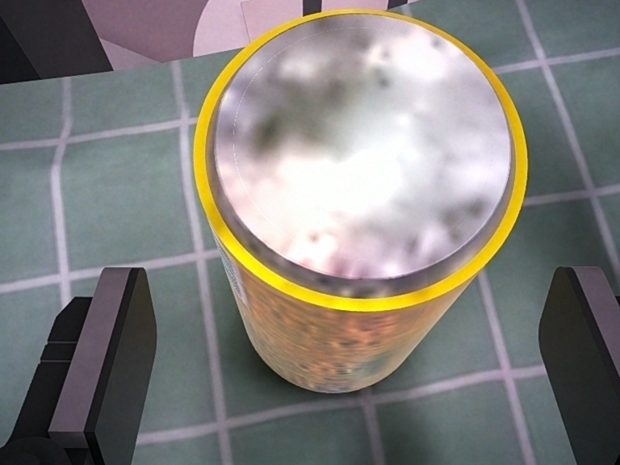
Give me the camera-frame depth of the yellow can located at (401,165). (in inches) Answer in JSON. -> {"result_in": 4.1}
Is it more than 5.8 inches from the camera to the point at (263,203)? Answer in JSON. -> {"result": false}
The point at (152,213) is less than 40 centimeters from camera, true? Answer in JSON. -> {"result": true}
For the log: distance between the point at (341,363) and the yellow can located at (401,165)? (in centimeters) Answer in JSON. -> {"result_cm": 5.3}
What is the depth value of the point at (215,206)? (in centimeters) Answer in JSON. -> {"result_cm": 10.5}
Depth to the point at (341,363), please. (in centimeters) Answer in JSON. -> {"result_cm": 14.2}
